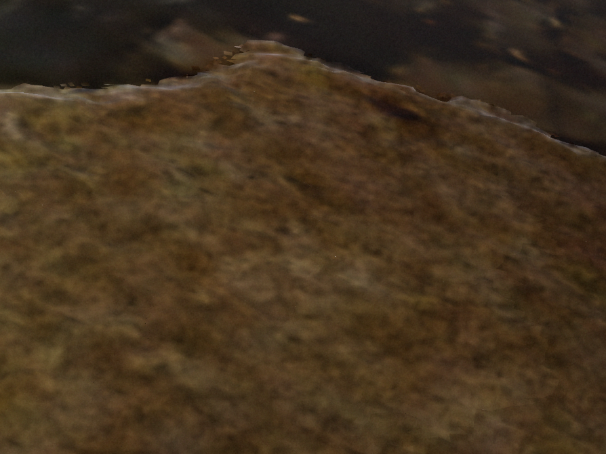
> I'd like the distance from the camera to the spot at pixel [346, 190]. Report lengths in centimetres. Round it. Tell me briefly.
26 centimetres, roughly.
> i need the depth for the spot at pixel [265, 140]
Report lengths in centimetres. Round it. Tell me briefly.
Roughly 27 centimetres.
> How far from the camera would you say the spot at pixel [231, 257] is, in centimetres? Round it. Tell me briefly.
The camera is 23 centimetres from the spot at pixel [231, 257].
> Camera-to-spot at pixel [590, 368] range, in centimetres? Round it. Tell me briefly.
I'd estimate 23 centimetres.
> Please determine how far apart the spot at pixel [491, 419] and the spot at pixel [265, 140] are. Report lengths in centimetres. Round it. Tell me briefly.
Straight line: 8 centimetres.
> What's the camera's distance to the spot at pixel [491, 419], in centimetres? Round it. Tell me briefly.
Close to 21 centimetres.
